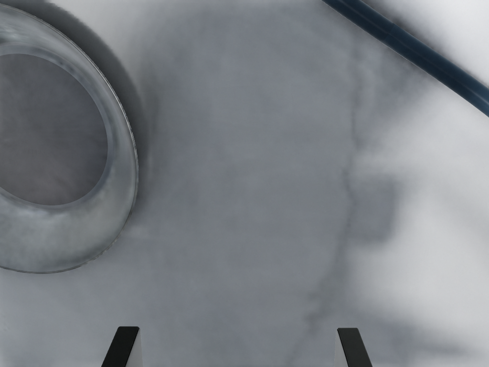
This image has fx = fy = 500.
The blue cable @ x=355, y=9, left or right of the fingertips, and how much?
Right 4.1 centimeters.
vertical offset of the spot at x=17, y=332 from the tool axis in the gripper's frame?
Down 7.8 centimeters.
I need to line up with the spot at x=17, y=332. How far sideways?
Left 14.3 centimeters.
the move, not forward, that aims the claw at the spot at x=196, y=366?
Left 2.7 centimeters, down 8.7 centimeters.
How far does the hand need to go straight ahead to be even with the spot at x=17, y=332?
12.1 centimeters.
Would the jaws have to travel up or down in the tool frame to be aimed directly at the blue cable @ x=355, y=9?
Up.
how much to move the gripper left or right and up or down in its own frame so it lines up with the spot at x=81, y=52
Left 6.5 centimeters, up 9.9 centimeters.
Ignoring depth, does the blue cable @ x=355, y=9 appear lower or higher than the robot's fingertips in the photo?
Higher.
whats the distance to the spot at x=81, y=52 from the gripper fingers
13.0 centimeters.
